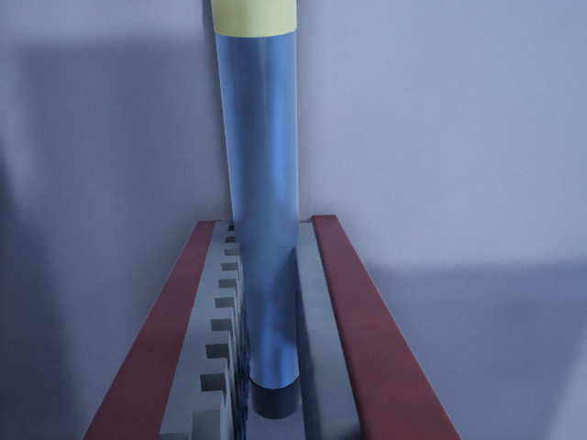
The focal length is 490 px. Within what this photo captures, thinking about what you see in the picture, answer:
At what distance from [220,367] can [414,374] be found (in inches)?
0.61

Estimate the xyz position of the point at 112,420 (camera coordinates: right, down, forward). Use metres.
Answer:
(-0.013, 0.014, 0.035)

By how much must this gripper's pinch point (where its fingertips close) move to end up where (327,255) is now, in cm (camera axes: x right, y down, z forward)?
(0.8, -0.5, -1.6)

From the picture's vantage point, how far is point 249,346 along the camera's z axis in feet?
0.237

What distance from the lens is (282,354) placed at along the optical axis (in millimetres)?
72

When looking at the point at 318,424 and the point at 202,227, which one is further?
the point at 202,227

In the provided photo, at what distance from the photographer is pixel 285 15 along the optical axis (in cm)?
4.8

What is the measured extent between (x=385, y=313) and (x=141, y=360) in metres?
0.023

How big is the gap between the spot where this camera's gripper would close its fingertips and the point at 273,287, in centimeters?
1.0

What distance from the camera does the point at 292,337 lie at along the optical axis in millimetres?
71

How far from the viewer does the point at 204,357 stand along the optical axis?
0.138 ft

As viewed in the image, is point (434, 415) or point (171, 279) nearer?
point (434, 415)

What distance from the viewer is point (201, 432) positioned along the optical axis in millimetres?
35

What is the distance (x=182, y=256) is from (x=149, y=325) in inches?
0.60

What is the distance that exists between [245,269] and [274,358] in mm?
16

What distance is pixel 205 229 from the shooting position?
0.224 feet

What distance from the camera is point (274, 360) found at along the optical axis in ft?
0.237

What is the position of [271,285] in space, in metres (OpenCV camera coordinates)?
(-0.003, 0.009, 0.065)

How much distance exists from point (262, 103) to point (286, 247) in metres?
0.019

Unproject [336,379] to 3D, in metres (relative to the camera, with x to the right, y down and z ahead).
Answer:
(0.003, 0.013, 0.039)

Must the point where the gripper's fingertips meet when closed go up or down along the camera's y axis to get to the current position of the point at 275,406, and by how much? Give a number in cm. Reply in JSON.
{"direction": "down", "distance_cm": 2.1}

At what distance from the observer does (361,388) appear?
0.037 m

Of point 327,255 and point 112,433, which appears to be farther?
point 327,255

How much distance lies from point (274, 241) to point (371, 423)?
0.100ft
